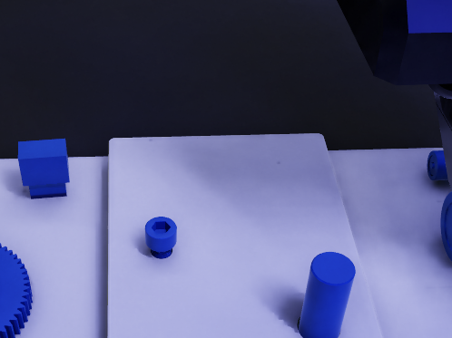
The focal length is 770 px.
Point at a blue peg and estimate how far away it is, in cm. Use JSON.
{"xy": [324, 294], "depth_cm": 27.3}
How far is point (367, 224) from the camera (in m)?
0.361
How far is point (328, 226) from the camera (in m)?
0.337
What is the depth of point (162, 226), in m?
0.316
